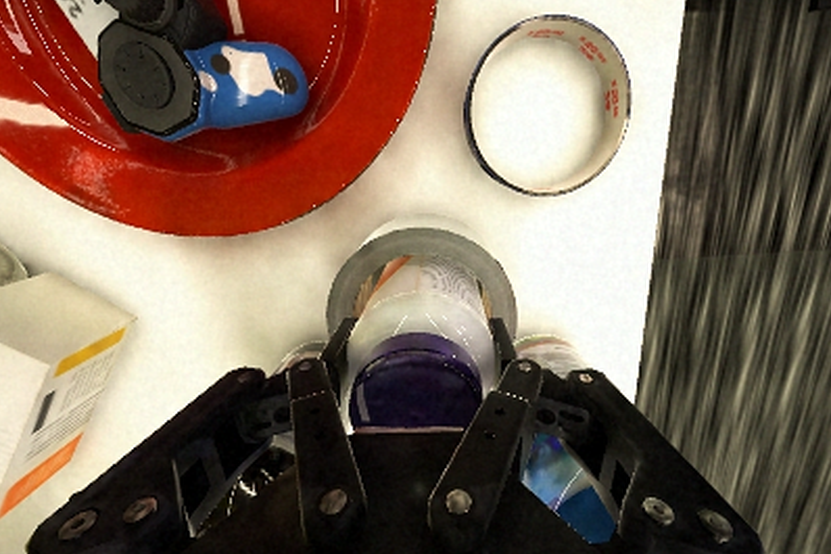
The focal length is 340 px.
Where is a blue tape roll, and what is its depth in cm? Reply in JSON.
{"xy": [591, 44], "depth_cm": 17.7}
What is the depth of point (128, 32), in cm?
14.7
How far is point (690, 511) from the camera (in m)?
0.069
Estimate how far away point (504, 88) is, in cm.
19.4
